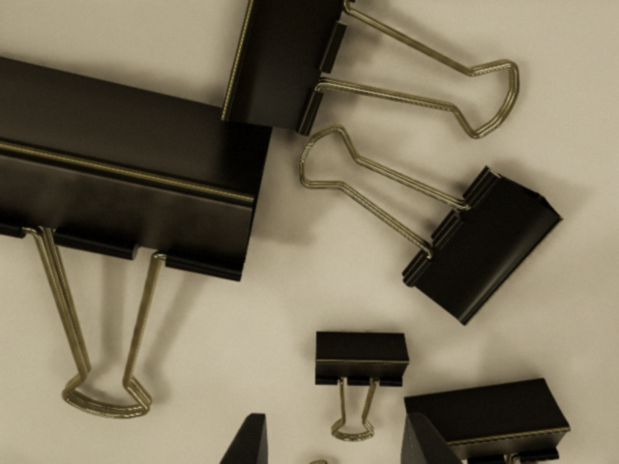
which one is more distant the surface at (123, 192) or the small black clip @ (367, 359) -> the small black clip @ (367, 359)
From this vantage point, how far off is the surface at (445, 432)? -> approximately 0.105 m
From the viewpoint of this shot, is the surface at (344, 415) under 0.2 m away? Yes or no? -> yes
